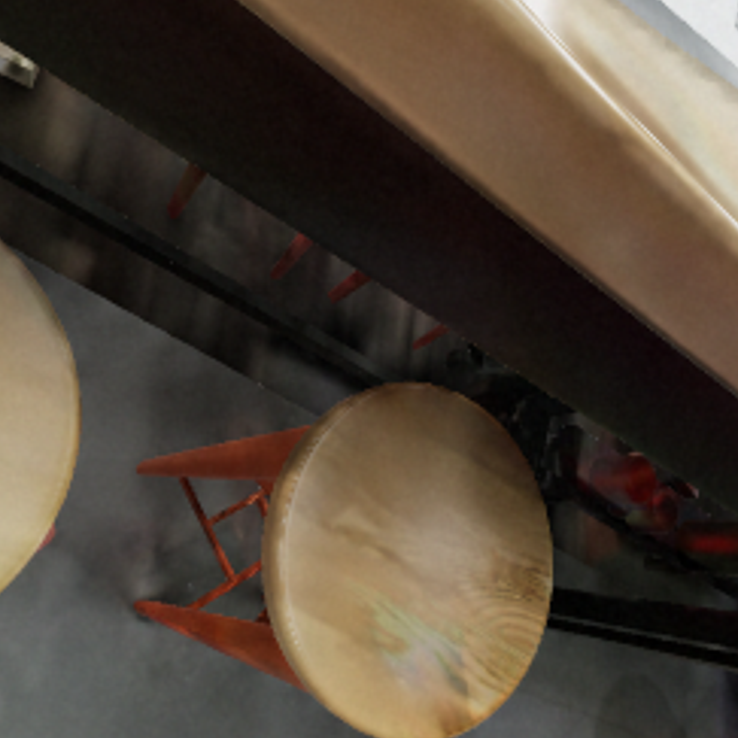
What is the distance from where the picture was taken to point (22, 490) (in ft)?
0.938

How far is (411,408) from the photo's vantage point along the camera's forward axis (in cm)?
51.1

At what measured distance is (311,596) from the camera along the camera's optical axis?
0.396m

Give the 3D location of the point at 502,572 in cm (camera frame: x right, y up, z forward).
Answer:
(12.1, -21.5, 52.7)

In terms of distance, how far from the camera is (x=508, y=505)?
555 mm

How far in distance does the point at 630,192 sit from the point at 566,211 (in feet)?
0.051

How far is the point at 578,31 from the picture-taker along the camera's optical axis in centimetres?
14.9

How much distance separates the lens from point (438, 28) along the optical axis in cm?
14.0

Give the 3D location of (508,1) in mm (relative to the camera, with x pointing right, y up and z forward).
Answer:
(25, 74, 136)

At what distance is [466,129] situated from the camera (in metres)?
0.160

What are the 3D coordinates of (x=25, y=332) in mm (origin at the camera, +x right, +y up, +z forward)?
(-236, 20, 315)

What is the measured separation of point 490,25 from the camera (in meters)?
0.138

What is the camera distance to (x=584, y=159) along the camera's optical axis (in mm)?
163
